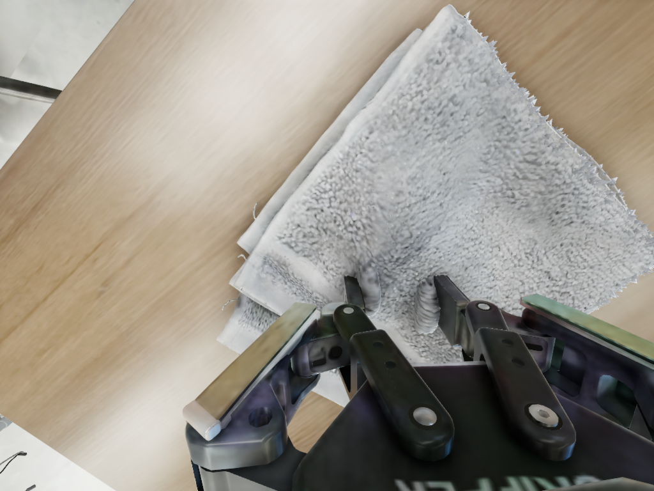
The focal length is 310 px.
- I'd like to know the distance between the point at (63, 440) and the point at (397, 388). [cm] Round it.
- About 28 cm
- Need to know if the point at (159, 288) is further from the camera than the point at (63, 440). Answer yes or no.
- No
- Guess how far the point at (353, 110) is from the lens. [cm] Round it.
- About 14 cm
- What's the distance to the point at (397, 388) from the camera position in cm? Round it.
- About 8 cm
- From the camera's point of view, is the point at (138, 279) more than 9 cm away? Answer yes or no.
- Yes
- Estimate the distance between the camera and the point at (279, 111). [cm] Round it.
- About 16 cm
